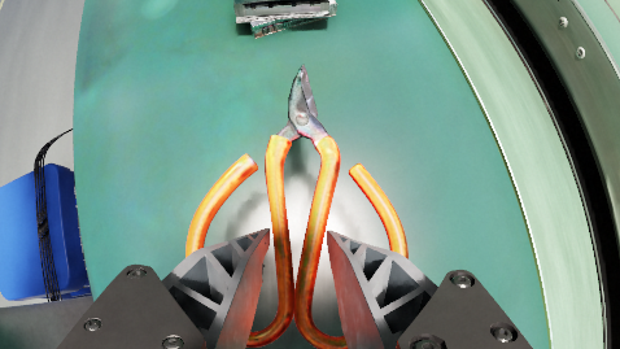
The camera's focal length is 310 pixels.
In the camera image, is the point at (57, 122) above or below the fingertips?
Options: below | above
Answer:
above
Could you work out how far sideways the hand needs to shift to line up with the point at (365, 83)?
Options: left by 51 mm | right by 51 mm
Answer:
right by 51 mm
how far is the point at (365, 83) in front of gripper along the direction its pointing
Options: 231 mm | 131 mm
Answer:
131 mm
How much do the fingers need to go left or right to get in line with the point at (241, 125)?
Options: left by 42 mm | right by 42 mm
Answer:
left by 42 mm
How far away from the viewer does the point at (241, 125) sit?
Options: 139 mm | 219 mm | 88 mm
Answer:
219 mm
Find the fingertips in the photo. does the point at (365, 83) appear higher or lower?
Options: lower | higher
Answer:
higher
